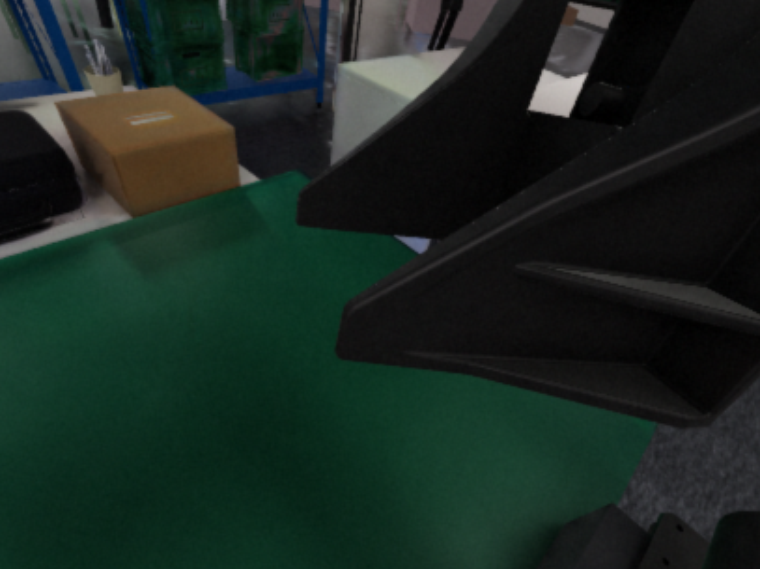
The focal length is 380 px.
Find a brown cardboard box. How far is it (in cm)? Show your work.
Location: (146, 127)
Opposite edges: (80, 161), (235, 139)
Size in the image = √((235 - 80)² + (161 - 139)²) = 157 px
Actual size ≈ 28.6 cm
Distance from the camera = focal length × actual size / size in the image = 380 × 28.6 / 157 = 69.2 cm
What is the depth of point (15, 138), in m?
0.590
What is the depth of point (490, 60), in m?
0.120
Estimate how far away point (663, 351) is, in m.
0.086
